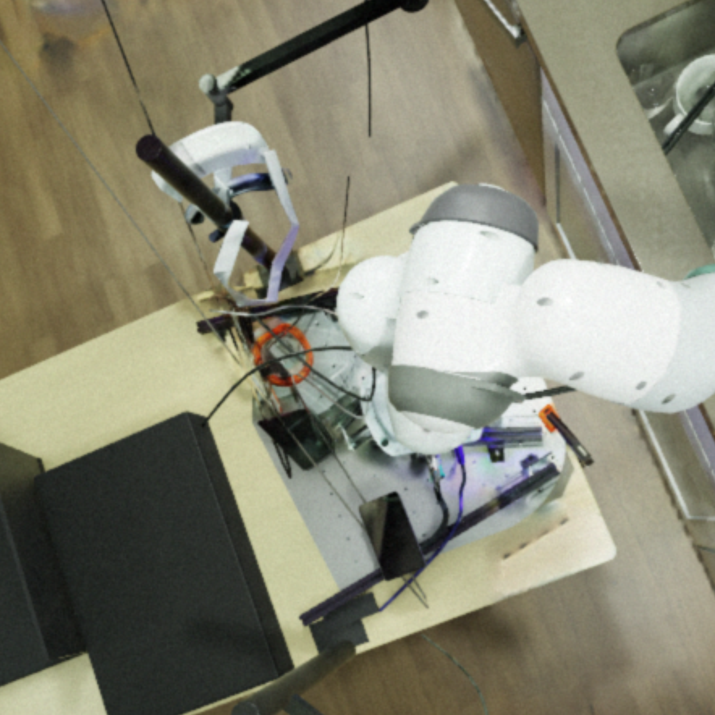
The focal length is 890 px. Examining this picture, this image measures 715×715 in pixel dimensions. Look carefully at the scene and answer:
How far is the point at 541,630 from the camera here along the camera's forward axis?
2065mm

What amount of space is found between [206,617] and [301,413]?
14.35 inches

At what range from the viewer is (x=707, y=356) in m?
0.709

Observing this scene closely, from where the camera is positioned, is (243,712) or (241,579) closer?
(243,712)

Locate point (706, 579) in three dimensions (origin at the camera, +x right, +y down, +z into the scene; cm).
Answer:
(79.5, 50.8, 200.3)

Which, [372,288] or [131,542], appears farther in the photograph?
[131,542]

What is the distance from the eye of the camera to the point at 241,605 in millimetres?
1399

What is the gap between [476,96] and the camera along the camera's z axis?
2321mm

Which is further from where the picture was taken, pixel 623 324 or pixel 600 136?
pixel 600 136

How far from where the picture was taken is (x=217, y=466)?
4.924 ft

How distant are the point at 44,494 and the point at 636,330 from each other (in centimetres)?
113.5

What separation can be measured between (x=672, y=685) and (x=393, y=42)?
1739 millimetres

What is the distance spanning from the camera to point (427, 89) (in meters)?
2.354

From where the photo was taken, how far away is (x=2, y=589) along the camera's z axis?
1.563 m

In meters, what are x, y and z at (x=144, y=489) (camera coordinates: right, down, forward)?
(-0.354, 0.220, 1.467)

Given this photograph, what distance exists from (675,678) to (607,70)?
1374 mm

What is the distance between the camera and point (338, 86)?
2.413 m
